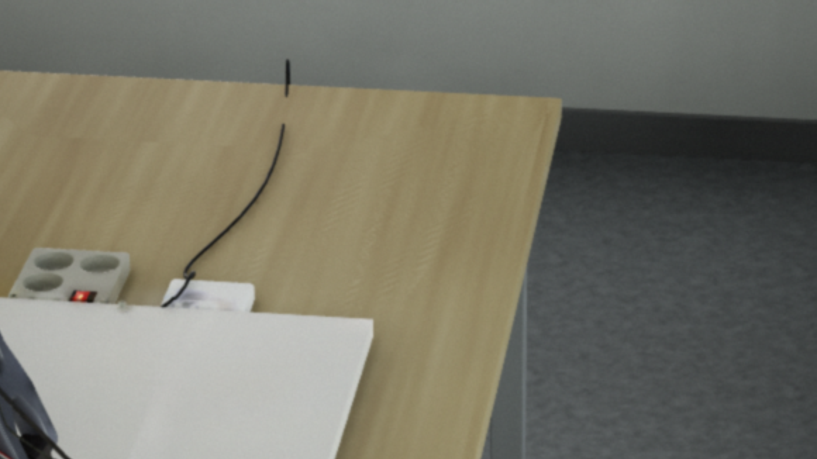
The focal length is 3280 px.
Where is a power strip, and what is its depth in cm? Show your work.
Pixel: (45, 275)
Edge pixels: (21, 272), (126, 278)
Size in the image = √((126 − 21)² + (278 − 272)²) = 105 px
Physical size ≈ 10.0 cm
Distance from the camera = focal length × physical size ÷ size in the image = 3280 × 10.0 ÷ 105 = 312.4 cm
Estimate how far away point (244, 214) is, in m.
3.261
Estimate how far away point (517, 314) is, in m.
3.552
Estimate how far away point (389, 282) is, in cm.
312.6
